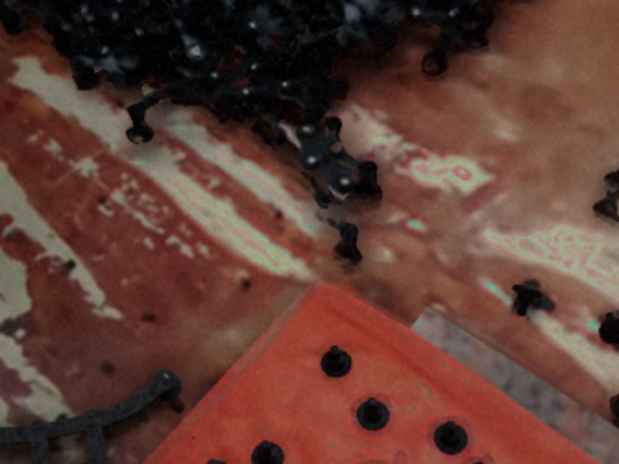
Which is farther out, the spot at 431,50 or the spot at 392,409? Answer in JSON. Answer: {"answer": "spot at 431,50"}
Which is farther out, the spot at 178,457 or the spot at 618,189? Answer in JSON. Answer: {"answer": "spot at 618,189"}
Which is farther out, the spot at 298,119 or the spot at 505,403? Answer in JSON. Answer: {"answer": "spot at 298,119"}
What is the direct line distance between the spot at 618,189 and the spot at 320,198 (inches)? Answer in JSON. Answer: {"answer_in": 5.9}
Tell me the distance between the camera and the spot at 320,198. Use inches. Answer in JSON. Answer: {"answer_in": 23.2}
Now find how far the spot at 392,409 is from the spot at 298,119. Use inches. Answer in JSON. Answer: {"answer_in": 7.4}
